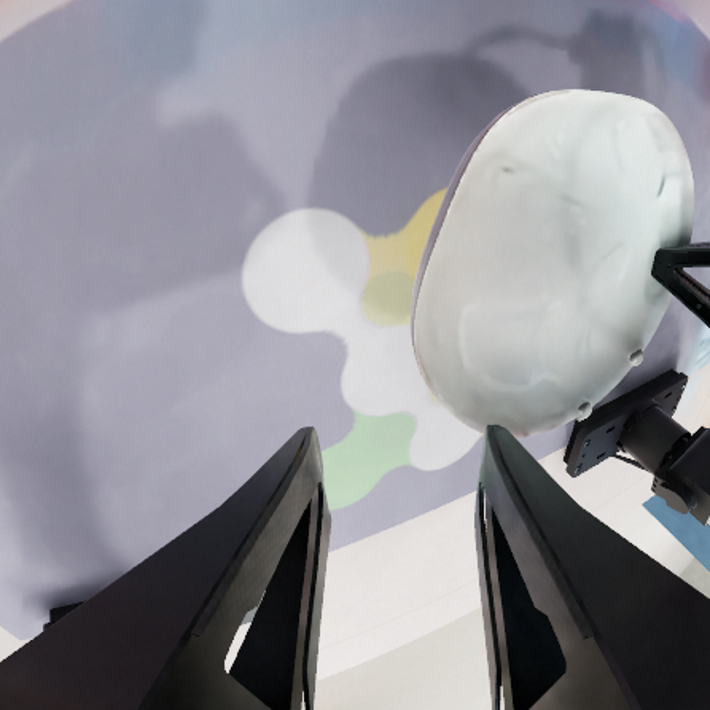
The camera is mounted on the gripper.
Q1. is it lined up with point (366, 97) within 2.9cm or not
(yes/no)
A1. no

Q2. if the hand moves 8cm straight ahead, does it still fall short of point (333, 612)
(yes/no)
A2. yes

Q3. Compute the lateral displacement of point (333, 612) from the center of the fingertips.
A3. I'd say 7.4cm left.

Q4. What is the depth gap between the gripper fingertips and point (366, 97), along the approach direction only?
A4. Estimated 16.2cm.

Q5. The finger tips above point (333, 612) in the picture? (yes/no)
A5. Yes.

